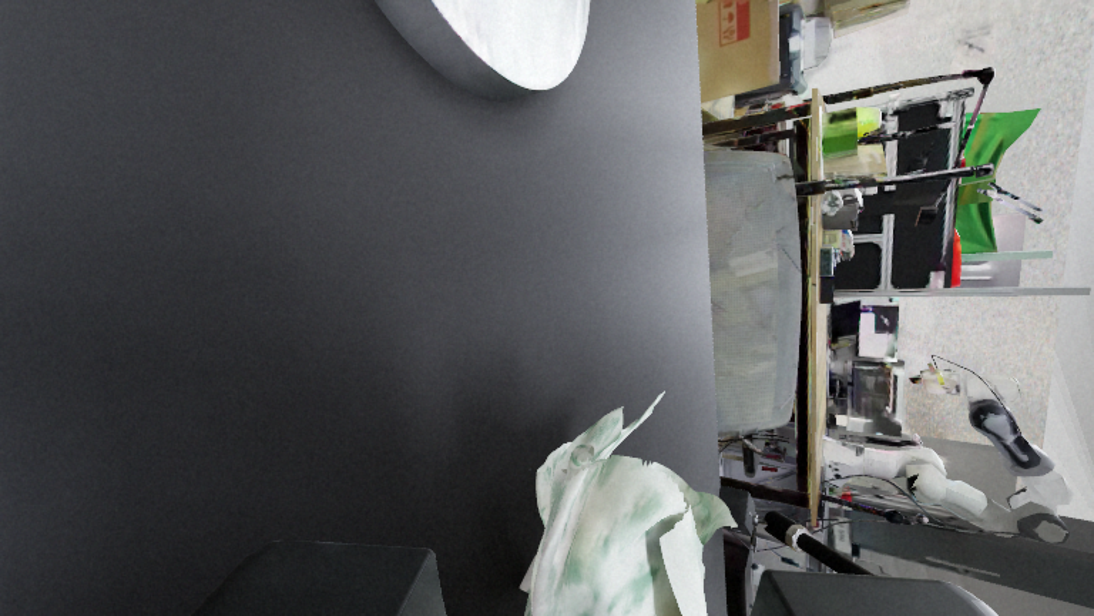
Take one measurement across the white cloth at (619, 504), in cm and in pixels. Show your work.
True size ≈ 6.3 cm
Endpoints: (537, 504), (725, 504)
Size in the image = 725 − 537 = 188 px
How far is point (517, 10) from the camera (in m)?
0.19
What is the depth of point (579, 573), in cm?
10.6
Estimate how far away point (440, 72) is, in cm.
18.1
